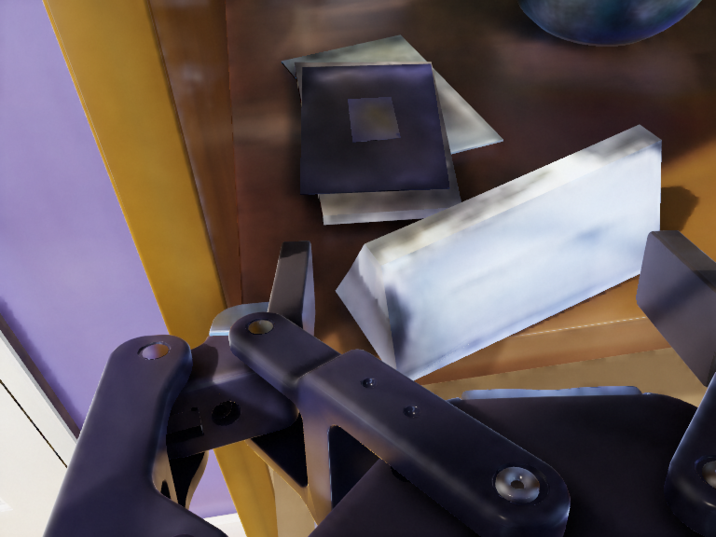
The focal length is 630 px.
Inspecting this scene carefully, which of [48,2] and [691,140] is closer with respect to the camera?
[48,2]

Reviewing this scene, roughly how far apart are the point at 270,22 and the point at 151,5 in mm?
230

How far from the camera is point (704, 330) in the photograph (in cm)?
13.4

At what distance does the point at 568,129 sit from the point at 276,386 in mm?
186

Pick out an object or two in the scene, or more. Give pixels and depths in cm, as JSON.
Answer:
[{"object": "white block", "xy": [452, 293], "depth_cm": 16.3}, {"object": "cards", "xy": [391, 116], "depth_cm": 24.0}]

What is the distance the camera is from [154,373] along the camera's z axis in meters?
0.105

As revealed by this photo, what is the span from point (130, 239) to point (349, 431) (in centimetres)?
61.4

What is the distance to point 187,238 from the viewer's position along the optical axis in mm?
130

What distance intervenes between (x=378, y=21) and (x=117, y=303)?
52.8 cm

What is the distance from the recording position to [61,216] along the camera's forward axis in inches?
24.39

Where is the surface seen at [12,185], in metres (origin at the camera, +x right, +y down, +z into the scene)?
(-0.322, -0.077, 0.584)

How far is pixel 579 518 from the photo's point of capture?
0.079 meters

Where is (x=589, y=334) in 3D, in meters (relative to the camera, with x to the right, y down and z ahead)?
(0.068, 0.019, 0.183)

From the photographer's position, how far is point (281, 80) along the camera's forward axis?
0.897 feet

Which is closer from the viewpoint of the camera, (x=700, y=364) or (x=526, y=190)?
(x=700, y=364)

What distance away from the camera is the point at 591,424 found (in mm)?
94

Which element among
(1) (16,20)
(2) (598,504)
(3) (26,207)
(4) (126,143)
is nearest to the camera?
(2) (598,504)

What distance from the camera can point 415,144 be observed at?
0.228 m
